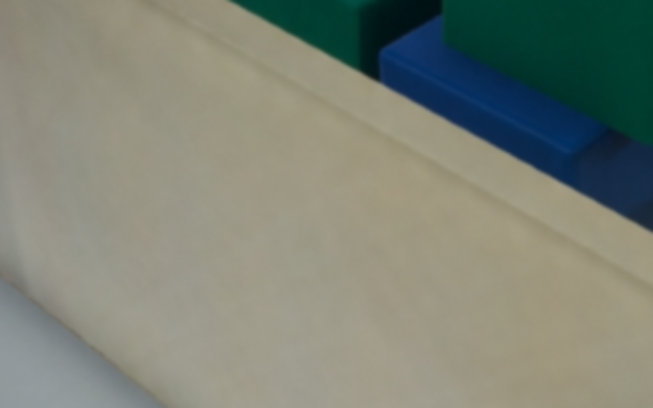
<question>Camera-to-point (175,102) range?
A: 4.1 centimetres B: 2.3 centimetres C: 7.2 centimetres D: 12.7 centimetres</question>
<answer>D</answer>
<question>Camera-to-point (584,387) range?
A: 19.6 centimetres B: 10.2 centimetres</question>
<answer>B</answer>
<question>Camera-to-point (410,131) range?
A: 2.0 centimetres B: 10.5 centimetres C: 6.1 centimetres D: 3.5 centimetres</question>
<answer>B</answer>
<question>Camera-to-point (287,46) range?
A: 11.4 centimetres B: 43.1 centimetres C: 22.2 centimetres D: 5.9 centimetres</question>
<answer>A</answer>
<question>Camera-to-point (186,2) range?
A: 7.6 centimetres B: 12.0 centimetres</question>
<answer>B</answer>
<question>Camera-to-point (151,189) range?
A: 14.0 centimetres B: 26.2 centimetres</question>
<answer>A</answer>
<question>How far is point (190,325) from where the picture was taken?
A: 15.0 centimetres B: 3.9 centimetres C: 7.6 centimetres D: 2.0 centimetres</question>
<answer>A</answer>
